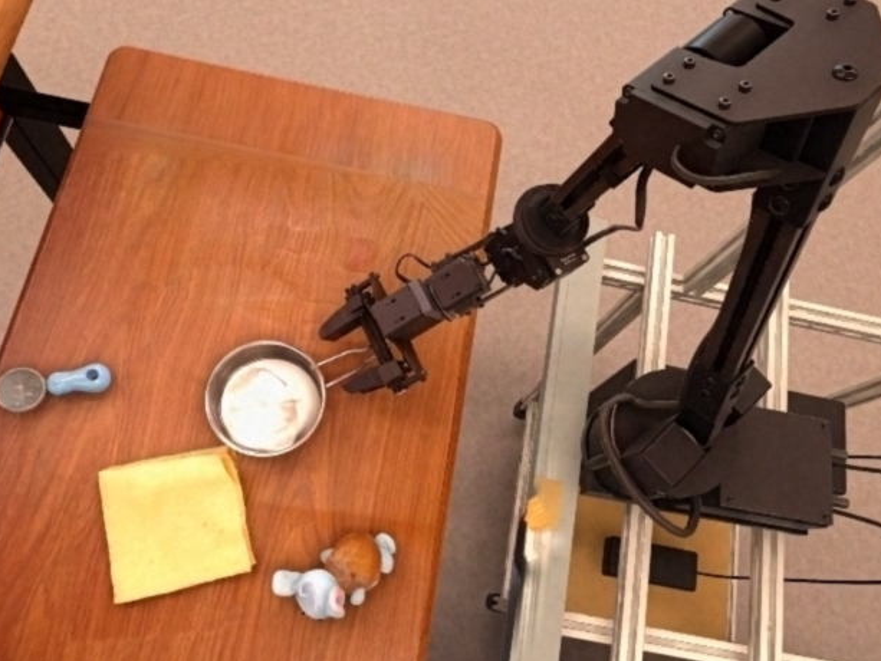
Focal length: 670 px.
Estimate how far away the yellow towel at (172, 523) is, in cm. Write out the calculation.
True size ≈ 10.7 cm
Endpoints: (106, 536), (245, 511)
Size in the image = √((245 − 106)² + (536 − 511)²) = 141 px
Depth = focal length × true size / size in the image = 670 × 10.7 / 141 = 50.8 cm
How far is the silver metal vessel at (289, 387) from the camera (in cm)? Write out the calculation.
True size ≈ 9.2 cm
Endpoints: (287, 452), (292, 344)
Size in the image = √((292 − 287)² + (452 − 344)²) = 108 px
Depth = focal length × true size / size in the image = 670 × 9.2 / 108 = 57.1 cm
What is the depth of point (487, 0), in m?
1.556
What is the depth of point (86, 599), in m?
0.516
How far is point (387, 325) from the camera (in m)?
0.515
